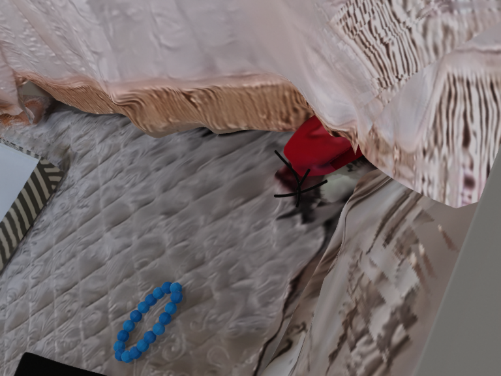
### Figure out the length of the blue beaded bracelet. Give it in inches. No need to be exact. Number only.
3

